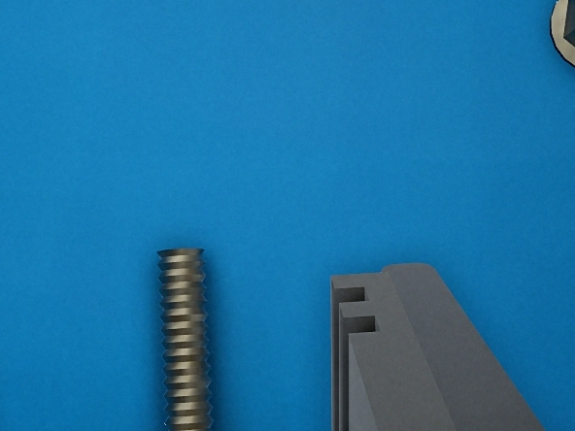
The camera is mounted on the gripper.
The camera's distance to the brass bolt at x=174, y=289 comes out to 9.5 centimeters.
The estimated depth of point x=339, y=215 from the camera is 10.1 centimeters.
Measured in 3D, the distance from point x=525, y=373 to the brass bolt at x=174, y=289 is 3.7 centimeters.
From the lens, the small metal nut at x=570, y=10 is about 10.3 centimeters away.
Point x=338, y=238 appears at a camera distance of 10.1 centimeters.
The 3D distance between point x=374, y=97 and the small metal nut at x=570, y=10 comes to 2.2 centimeters.
Point x=193, y=42 is at a depth of 10.2 centimeters.
